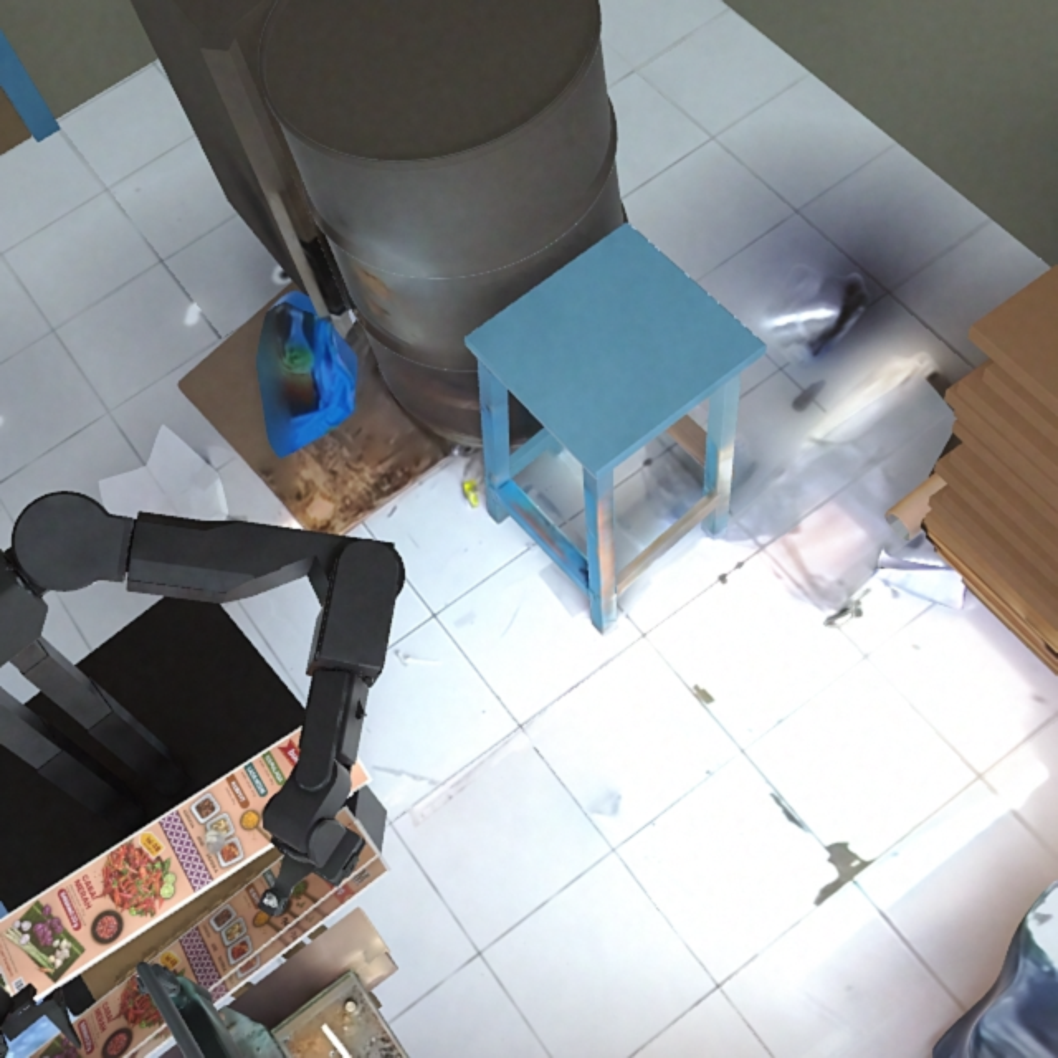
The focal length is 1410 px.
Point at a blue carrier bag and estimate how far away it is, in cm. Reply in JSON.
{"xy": [306, 402], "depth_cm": 305.7}
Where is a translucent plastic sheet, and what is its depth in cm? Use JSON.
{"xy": [814, 546], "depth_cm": 278.0}
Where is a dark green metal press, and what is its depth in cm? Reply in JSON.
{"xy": [192, 1015], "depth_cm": 168.7}
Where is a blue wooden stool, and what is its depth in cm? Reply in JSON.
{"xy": [633, 308], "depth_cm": 241.3}
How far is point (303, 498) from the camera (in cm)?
300.4
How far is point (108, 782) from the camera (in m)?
2.324
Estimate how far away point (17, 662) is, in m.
1.949
